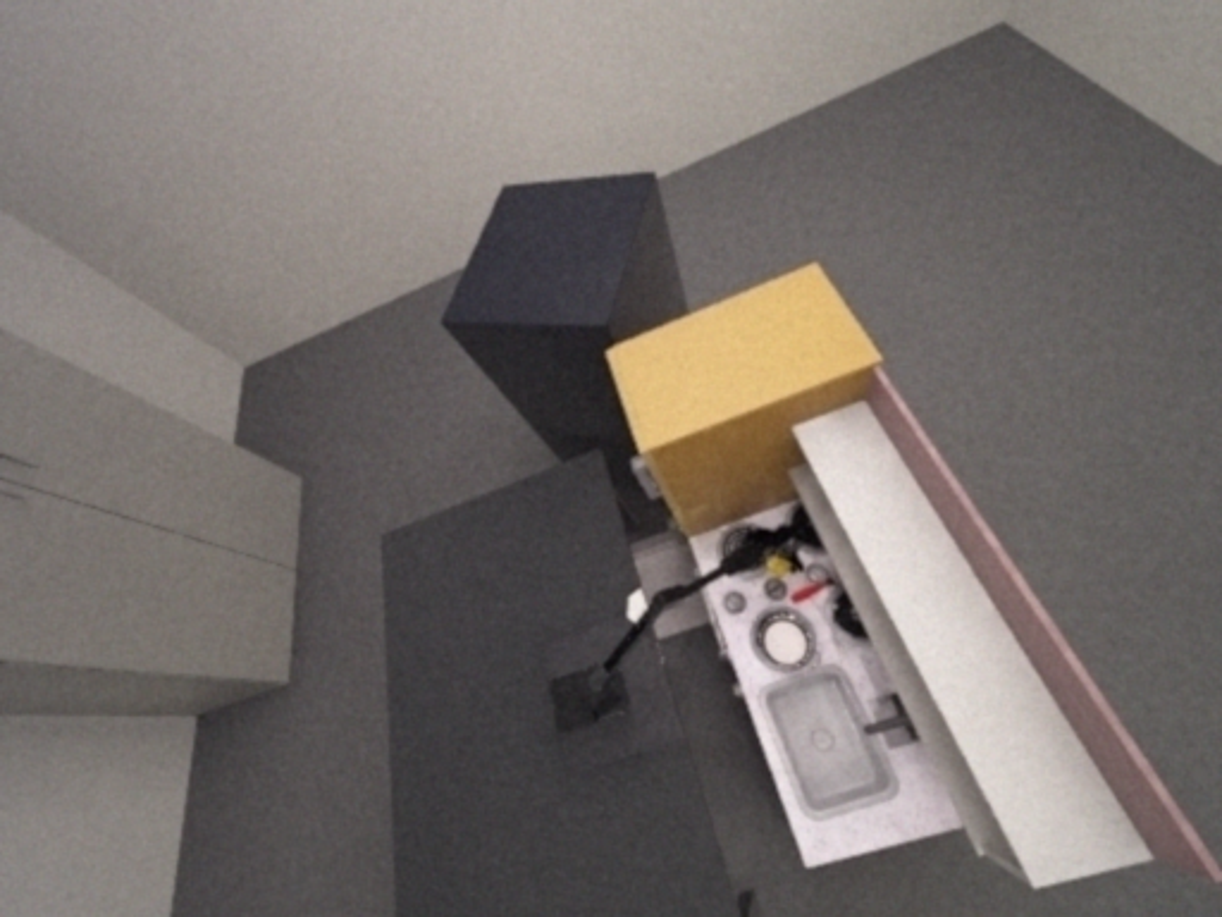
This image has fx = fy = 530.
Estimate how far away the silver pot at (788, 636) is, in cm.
106.0
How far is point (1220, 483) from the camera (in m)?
1.438
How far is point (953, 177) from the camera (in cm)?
213.5
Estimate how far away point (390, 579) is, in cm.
148.1
